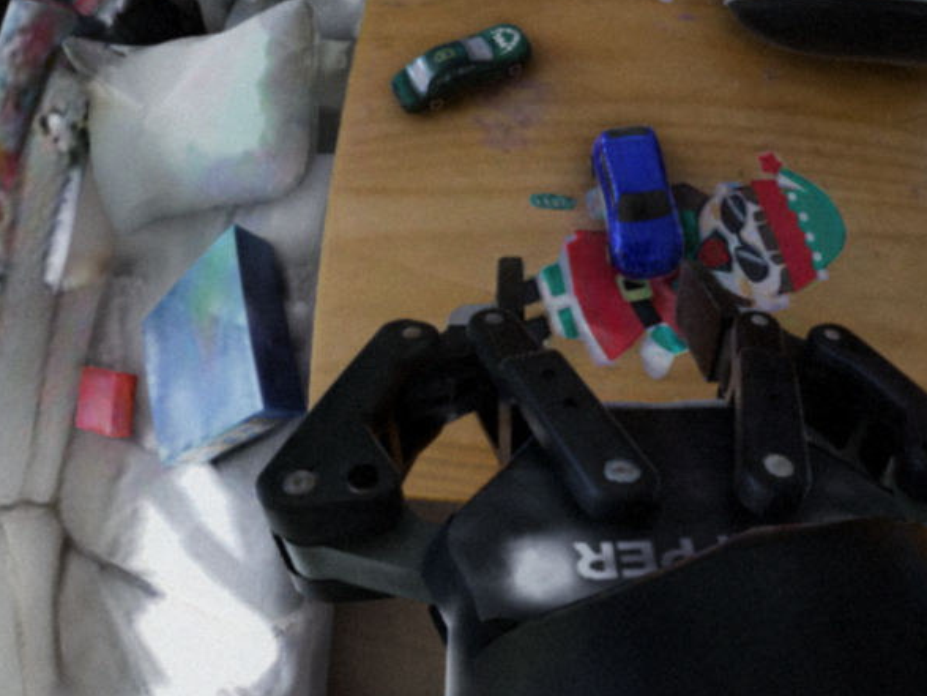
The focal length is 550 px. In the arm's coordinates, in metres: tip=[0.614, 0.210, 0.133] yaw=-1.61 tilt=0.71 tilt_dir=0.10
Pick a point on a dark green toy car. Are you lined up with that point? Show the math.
Dark green toy car: pixel (500, 48)
Going straight down, the gripper lands at: (591, 321)
Error right in the picture ≈ -0.038 m
Error up in the picture ≈ 0.135 m
Picture right, in the arm's axes = (cos(yaw), sin(yaw)) = (cos(-1.61), sin(-1.61)) = (-0.039, -0.999)
Picture up, in the arm's axes = (-sin(yaw), cos(yaw)) = (0.999, -0.039)
Move = error right × picture right + error up × picture up = -0.038 × (-0.039, -0.999) + 0.135 × (0.999, -0.039) = (0.136, 0.033) m
New position = tip + move = (0.614, 0.210) + (0.136, 0.033) = (0.750, 0.243) m
Distance to move = √(0.136² + 0.033²) = 0.140 m
Lined up (within 0.02 m)? 0.140 ≥ 0.02, so no
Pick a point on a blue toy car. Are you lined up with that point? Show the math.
Blue toy car: pixel (658, 250)
Going straight down, the gripper lands at: (591, 321)
Error right in the picture ≈ 0.028 m
Error up in the picture ≈ 0.026 m
Picture right, in the arm's axes = (cos(yaw), sin(yaw)) = (cos(-1.61), sin(-1.61)) = (-0.039, -0.999)
Picture up, in the arm's axes = (-sin(yaw), cos(yaw)) = (0.999, -0.039)
Move = error right × picture right + error up × picture up = 0.028 × (-0.039, -0.999) + 0.026 × (0.999, -0.039) = (0.025, -0.029) m
New position = tip + move = (0.614, 0.210) + (0.025, -0.029) = (0.639, 0.181) m
Distance to move = √(0.025² + (-0.029)²) = 0.038 m
Lined up (within 0.02 m)? 0.038 ≥ 0.02, so no
